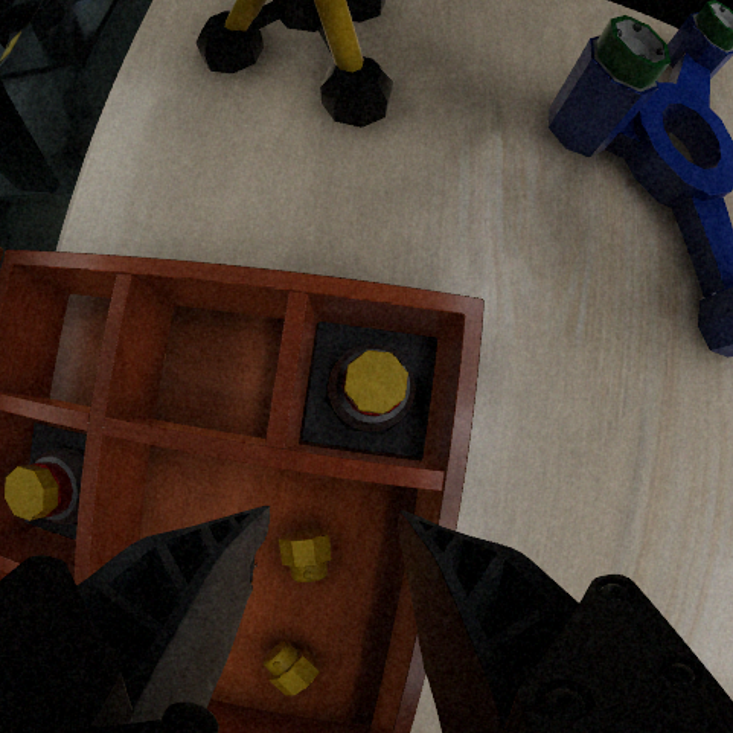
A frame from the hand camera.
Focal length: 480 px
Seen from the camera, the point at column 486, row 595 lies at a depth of 70 mm.
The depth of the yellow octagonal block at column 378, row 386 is 158 mm.
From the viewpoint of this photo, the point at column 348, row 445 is 190 mm away.
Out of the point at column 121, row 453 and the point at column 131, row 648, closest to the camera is the point at column 131, row 648.
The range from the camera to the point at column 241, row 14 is 193 mm.
